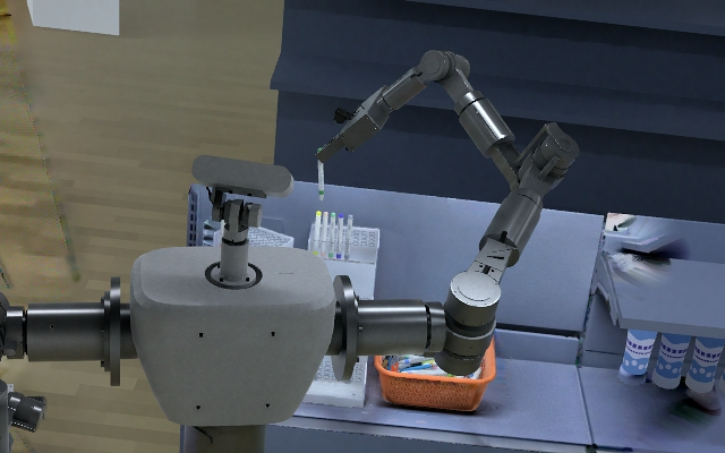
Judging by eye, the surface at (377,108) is 8 feet from the camera.
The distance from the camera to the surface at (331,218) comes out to 9 feet.
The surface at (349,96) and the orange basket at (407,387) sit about 6 feet from each other.
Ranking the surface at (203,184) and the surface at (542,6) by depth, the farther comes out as the surface at (542,6).
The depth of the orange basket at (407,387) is 9 feet.
